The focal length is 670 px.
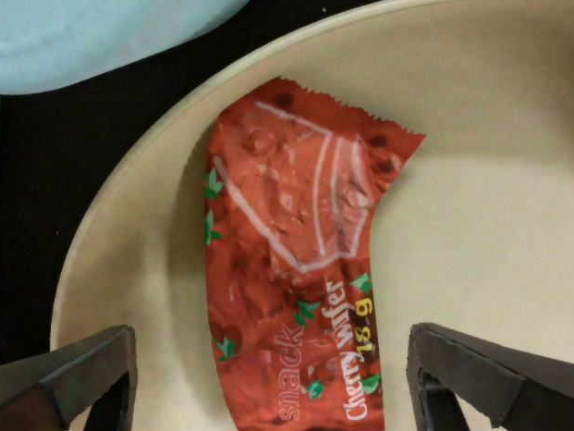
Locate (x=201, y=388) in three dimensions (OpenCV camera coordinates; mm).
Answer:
(-28, 56, 217)

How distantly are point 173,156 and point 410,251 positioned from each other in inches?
2.95

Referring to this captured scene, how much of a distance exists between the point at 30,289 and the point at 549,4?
0.554 feet

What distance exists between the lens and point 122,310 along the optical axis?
18.9 cm

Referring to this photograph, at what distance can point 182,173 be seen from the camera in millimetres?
175

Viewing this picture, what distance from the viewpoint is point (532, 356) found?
11.6cm

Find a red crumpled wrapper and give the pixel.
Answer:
(262, 187)

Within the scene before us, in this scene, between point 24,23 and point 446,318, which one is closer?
point 24,23

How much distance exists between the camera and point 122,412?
14.4 centimetres

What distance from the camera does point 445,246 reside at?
7.65 inches

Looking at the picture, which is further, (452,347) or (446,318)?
(446,318)

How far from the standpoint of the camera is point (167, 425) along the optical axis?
211 millimetres

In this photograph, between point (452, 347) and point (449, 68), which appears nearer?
point (452, 347)

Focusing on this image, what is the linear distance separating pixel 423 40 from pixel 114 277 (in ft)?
0.323

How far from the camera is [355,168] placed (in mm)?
167

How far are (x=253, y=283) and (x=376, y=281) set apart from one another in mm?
43

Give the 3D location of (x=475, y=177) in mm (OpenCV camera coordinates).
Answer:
(51, -10, 184)

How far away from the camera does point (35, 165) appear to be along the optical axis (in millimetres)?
195
